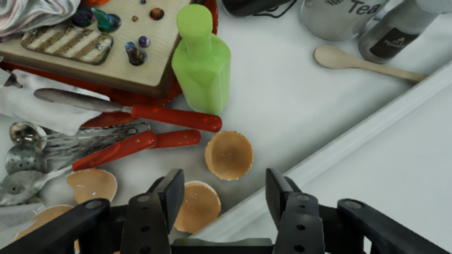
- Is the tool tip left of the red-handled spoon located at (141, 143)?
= no
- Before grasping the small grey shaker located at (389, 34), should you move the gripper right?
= yes
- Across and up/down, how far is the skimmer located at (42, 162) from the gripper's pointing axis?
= left: 18.7 cm; down: 1.1 cm
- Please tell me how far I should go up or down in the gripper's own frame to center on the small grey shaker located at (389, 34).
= up: 11.9 cm
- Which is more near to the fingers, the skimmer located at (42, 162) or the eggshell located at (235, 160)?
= eggshell
